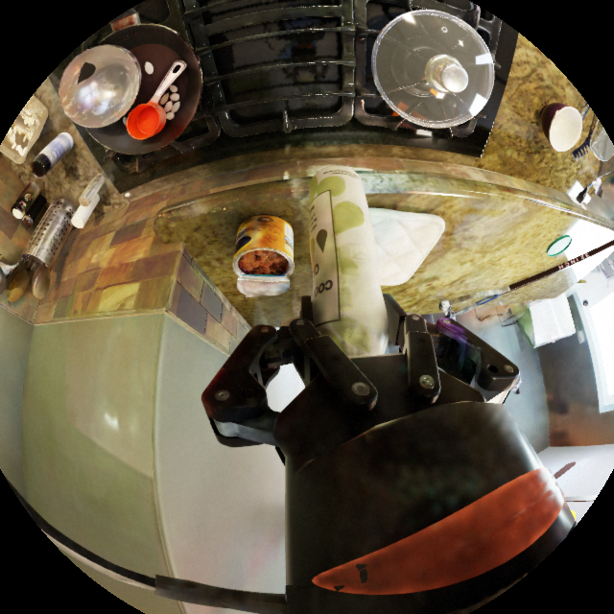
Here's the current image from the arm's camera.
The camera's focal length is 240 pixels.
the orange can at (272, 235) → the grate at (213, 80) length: 244mm
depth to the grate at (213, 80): 196mm
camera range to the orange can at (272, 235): 293mm
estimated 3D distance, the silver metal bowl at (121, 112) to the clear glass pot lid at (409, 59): 374mm
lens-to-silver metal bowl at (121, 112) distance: 171mm
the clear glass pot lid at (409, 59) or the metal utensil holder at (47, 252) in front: The clear glass pot lid
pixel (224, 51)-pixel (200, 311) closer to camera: Pixel (224, 51)
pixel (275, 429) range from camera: 72mm
